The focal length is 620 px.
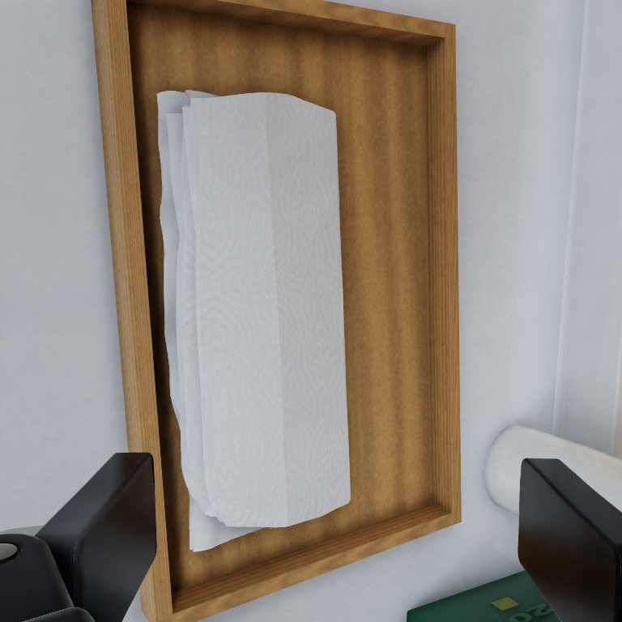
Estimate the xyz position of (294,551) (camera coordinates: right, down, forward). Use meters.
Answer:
(-0.009, 0.131, 0.336)

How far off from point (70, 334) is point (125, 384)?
3.3 cm

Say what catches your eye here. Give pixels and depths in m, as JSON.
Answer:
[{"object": "wooden tray", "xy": [119, 124], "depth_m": 0.254}, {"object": "white towel", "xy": [232, 417], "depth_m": 0.289}]

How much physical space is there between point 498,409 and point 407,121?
203 mm

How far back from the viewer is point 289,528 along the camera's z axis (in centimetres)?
33.5

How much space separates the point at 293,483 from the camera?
31.1cm

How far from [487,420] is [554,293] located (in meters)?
0.11

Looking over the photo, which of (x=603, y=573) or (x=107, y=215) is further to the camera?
(x=107, y=215)

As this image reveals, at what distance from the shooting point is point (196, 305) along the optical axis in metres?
0.28

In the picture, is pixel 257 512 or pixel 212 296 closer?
pixel 212 296

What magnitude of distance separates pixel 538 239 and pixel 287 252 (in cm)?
21.5

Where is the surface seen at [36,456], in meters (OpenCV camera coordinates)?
(-0.121, 0.064, 0.272)

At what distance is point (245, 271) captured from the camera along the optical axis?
11.26 inches

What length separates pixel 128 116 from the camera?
0.26m

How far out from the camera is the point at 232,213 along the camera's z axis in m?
0.28

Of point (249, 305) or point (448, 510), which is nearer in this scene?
point (249, 305)

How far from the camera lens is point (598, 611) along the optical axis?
3.48 inches

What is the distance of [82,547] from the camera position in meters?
0.09
